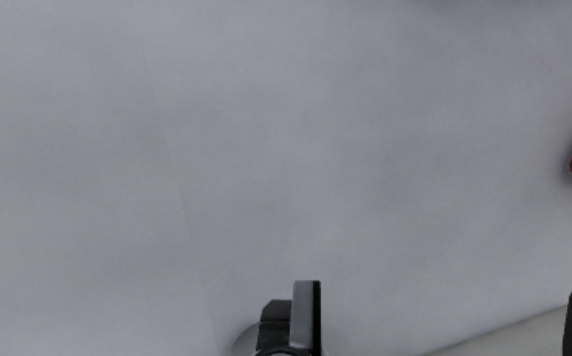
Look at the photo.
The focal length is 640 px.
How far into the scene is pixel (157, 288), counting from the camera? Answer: 32.3 centimeters
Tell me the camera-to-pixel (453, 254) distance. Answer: 37.6 centimeters
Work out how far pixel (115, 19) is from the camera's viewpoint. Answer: 25.1 centimeters
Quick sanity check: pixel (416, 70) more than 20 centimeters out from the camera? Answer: yes
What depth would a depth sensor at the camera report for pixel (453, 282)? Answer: 39.0 centimeters
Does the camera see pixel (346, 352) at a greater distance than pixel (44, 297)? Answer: yes
